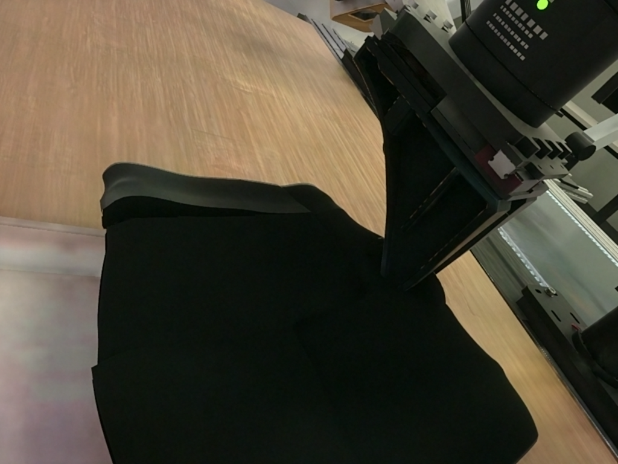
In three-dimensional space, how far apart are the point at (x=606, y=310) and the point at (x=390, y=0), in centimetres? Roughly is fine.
64
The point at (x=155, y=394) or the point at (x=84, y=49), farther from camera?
point at (x=84, y=49)
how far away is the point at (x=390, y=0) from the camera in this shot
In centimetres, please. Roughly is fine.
22
